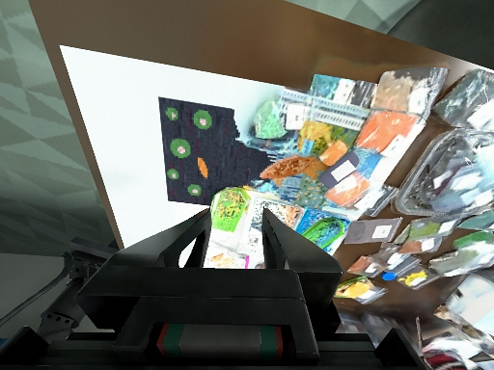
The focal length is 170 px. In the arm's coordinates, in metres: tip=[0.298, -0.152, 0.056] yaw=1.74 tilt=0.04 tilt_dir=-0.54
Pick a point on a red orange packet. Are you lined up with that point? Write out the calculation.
Red orange packet: at (400, 129)
Where the gripper would land: (243, 163)
Error right in the image: about 0.191 m
Error up in the image: about 0.048 m
Image right, in the arm's axes = (cos(yaw), sin(yaw)) = (cos(1.74), sin(1.74)) = (-0.168, 0.986)
Image up, in the arm's axes = (-sin(yaw), cos(yaw)) = (-0.986, -0.168)
Move = error right * image right + error up * image up = 0.191 * (-0.168, 0.986) + 0.048 * (-0.986, -0.168) = (-0.079, 0.180) m
Target = tip + move = (0.298, -0.152) + (-0.079, 0.180) = (0.219, 0.028) m
Distance to move = sqrt((-0.079)^2 + 0.180^2) = 0.197 m
Lined up (within 0.02 m)? 0.197 >= 0.02, so no
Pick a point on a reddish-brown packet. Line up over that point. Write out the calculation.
Reddish-brown packet: at (370, 269)
Where the gripper would land: (243, 163)
Error right in the image: about 0.249 m
Error up in the image: about -0.218 m
Image right, in the arm's axes = (cos(yaw), sin(yaw)) = (cos(1.74), sin(1.74)) = (-0.168, 0.986)
Image up, in the arm's axes = (-sin(yaw), cos(yaw)) = (-0.986, -0.168)
Move = error right * image right + error up * image up = 0.249 * (-0.168, 0.986) + (-0.218) * (-0.986, -0.168) = (0.173, 0.282) m
Target = tip + move = (0.298, -0.152) + (0.173, 0.282) = (0.471, 0.130) m
Distance to move = sqrt(0.173^2 + 0.282^2) = 0.331 m
Already lined up (within 0.02 m)? 0.331 >= 0.02, so no
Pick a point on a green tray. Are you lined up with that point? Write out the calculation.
Green tray: at (221, 216)
Where the gripper would land: (243, 163)
Error right in the image: about -0.037 m
Error up in the image: about -0.089 m
Image right, in the arm's axes = (cos(yaw), sin(yaw)) = (cos(1.74), sin(1.74)) = (-0.168, 0.986)
Image up, in the arm's axes = (-sin(yaw), cos(yaw)) = (-0.986, -0.168)
Move = error right * image right + error up * image up = -0.037 * (-0.168, 0.986) + (-0.089) * (-0.986, -0.168) = (0.094, -0.022) m
Target = tip + move = (0.298, -0.152) + (0.094, -0.022) = (0.392, -0.174) m
Distance to move = sqrt(0.094^2 + (-0.022)^2) = 0.097 m
Lined up (within 0.02 m)? 0.097 >= 0.02, so no
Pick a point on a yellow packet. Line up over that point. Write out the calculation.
Yellow packet: at (366, 295)
Where the gripper would land: (243, 163)
Error right in the image: about 0.263 m
Error up in the image: about -0.300 m
Image right, in the arm's axes = (cos(yaw), sin(yaw)) = (cos(1.74), sin(1.74)) = (-0.168, 0.986)
Image up, in the arm's axes = (-sin(yaw), cos(yaw)) = (-0.986, -0.168)
Move = error right * image right + error up * image up = 0.263 * (-0.168, 0.986) + (-0.300) * (-0.986, -0.168) = (0.252, 0.310) m
Target = tip + move = (0.298, -0.152) + (0.252, 0.310) = (0.550, 0.158) m
Distance to move = sqrt(0.252^2 + 0.310^2) = 0.400 m
Already lined up (within 0.02 m)? 0.400 >= 0.02, so no
